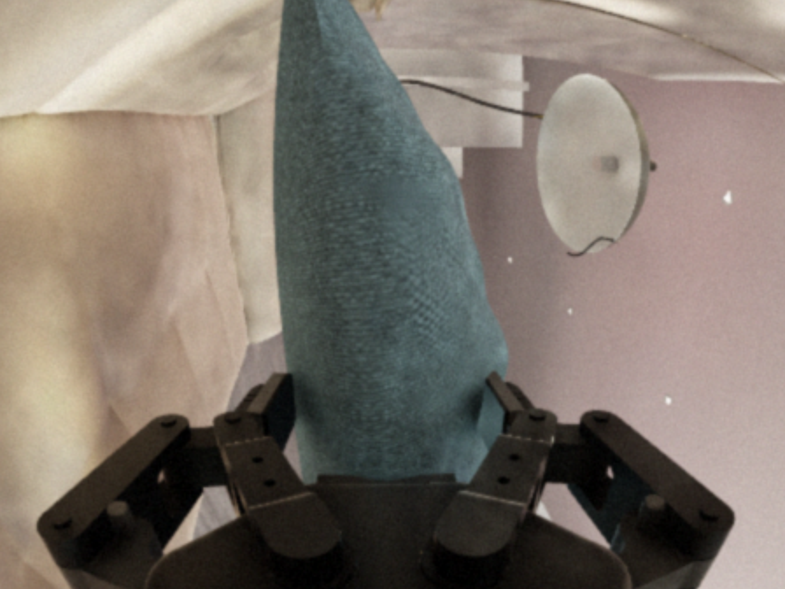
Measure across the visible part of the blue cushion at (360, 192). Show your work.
Physical span ≈ 6.8 cm
Endpoints: (273, 202), (458, 182)
Span in pixels = sqrt((458 - 273)^2 + (202 - 182)^2) = 186 px
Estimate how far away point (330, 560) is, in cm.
4.7
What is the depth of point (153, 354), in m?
0.418
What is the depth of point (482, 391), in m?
0.131
